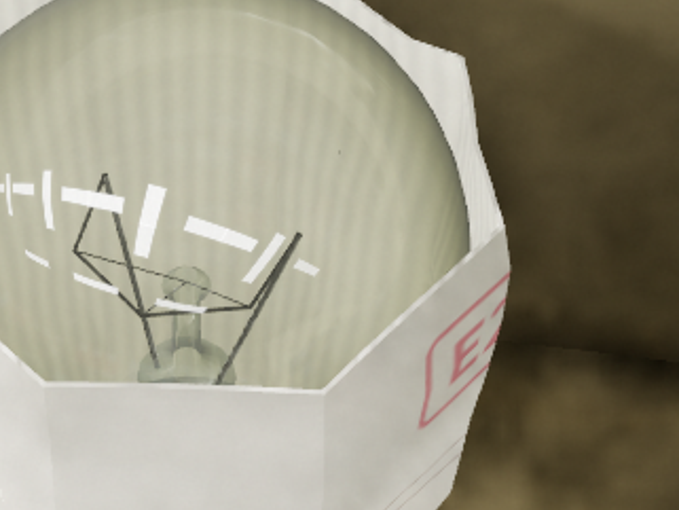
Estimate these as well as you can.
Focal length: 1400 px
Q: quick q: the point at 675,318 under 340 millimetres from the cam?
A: Yes
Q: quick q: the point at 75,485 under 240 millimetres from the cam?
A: Yes
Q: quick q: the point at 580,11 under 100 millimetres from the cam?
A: No
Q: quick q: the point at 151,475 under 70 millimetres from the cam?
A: No
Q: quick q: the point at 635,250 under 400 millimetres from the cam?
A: Yes
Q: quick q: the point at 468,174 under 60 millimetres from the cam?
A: No
